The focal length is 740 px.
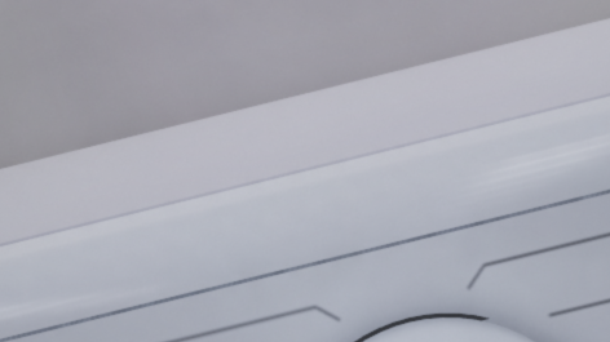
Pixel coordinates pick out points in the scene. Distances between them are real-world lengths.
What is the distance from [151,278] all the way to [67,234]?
3.2 centimetres

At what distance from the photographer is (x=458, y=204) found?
0.403 feet

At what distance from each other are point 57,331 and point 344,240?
51 millimetres

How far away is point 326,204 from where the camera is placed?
12.8 centimetres

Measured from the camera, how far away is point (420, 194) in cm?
12.5

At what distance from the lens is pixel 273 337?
0.404 feet

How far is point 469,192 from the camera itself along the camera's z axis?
0.404 ft

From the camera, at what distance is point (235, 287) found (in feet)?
0.411

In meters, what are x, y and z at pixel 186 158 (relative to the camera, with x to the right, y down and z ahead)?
(-0.039, -0.004, 0.254)

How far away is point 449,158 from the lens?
0.129 meters

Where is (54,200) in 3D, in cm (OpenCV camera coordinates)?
(-7.2, 0.9, 22.3)

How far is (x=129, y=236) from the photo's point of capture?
13.4 cm

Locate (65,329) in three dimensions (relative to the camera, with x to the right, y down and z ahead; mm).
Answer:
(-40, 27, 128)

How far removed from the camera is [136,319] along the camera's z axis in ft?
0.415
